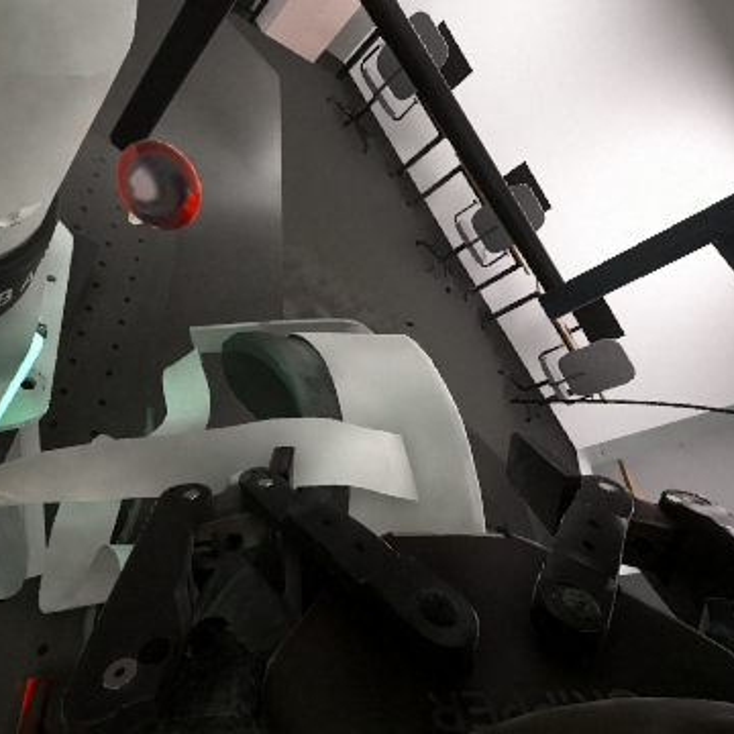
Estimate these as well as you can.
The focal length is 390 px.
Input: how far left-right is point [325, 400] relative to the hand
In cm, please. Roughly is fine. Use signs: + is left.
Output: +3
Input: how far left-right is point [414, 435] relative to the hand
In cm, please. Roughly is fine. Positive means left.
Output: -1
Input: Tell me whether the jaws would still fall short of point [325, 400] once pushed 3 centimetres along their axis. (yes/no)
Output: No
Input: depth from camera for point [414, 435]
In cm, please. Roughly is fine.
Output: 18
